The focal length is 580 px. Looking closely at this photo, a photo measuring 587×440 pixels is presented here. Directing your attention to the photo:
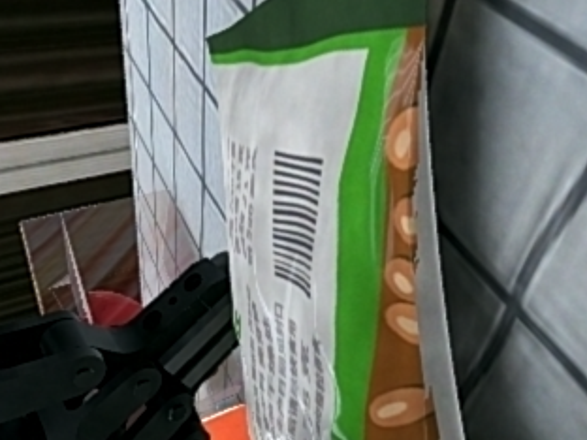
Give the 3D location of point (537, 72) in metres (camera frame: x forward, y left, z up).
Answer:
(0.085, -0.038, 0.023)

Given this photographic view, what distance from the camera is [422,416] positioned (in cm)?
10.3

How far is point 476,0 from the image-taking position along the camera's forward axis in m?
0.09

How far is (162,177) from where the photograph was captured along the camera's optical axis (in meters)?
0.33

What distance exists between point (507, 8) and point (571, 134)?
2.3 cm

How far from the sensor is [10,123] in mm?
735

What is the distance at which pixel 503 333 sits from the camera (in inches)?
4.26

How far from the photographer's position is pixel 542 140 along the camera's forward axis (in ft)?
0.29

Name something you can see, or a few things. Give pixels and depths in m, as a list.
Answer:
- snack bag (365, 422): 0.110 m

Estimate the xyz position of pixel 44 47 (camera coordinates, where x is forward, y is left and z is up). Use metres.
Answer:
(0.724, 0.296, 0.213)

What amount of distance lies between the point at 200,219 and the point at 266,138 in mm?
163

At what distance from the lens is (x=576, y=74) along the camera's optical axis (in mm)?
79

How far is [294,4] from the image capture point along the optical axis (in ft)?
0.37
